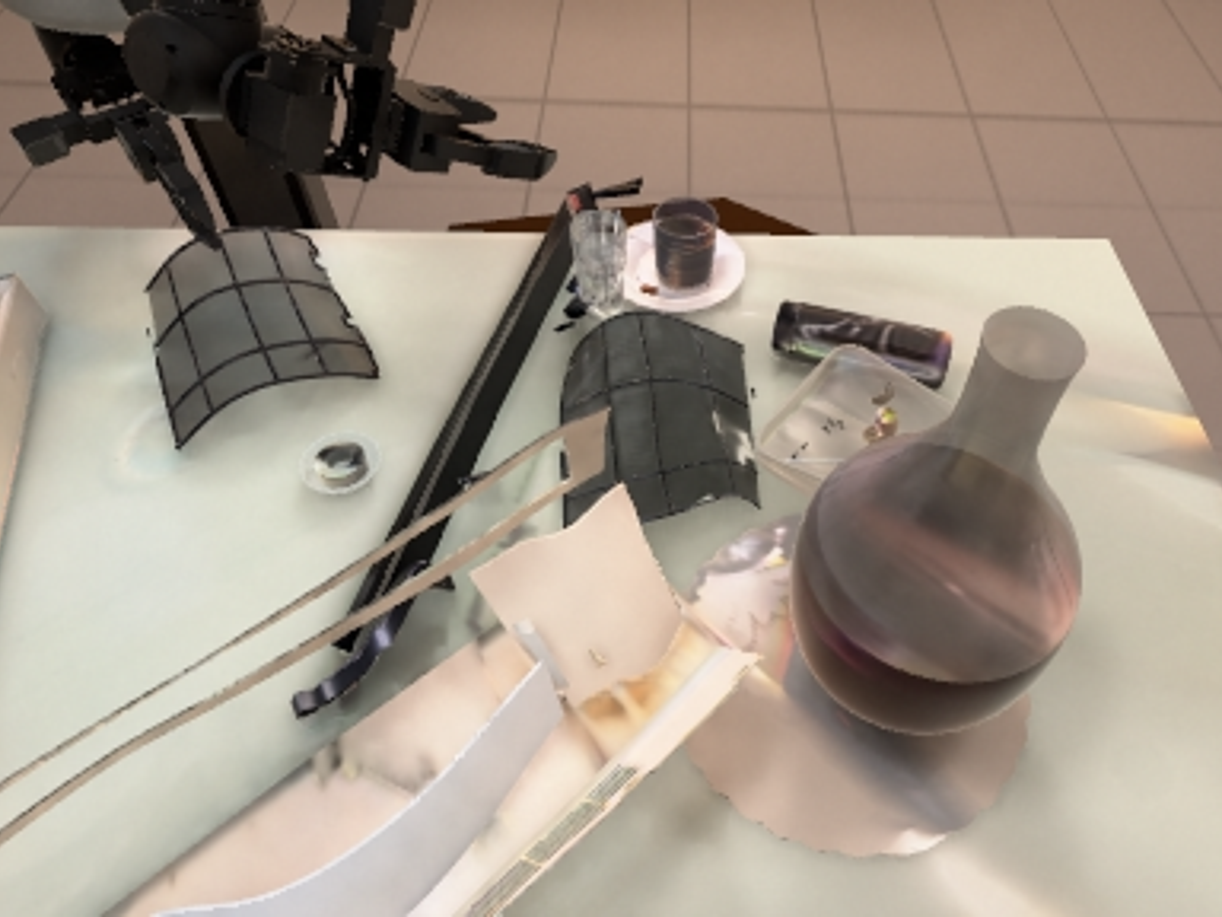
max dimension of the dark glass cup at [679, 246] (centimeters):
12
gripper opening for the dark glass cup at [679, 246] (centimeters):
8
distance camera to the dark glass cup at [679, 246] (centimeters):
116
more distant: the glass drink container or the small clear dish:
small clear dish
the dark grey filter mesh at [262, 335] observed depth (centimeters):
107
